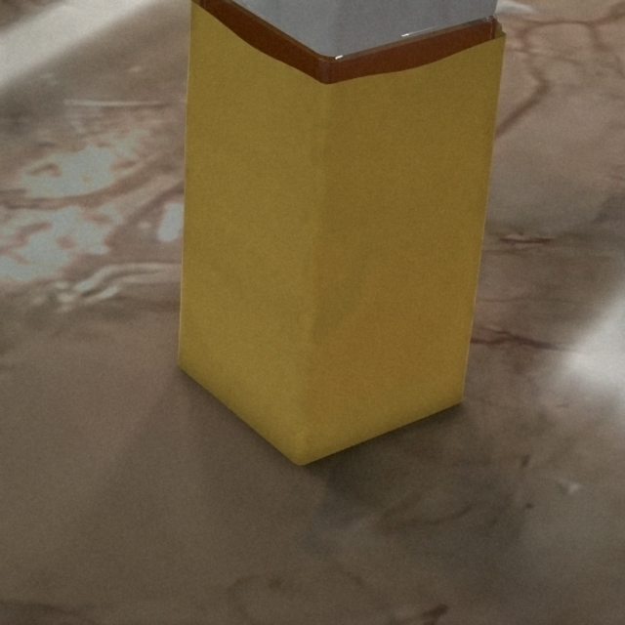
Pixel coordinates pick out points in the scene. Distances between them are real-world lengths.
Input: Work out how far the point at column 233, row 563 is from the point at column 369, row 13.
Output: About 12.9 cm
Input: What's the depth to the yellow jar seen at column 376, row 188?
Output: About 48.7 cm
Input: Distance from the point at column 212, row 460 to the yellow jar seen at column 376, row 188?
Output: About 8.2 cm
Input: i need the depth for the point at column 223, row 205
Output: About 51.1 cm
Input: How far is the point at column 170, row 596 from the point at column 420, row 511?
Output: About 6.8 cm
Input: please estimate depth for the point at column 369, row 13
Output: About 46.1 cm
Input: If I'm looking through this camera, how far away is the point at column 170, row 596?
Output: About 47.3 cm
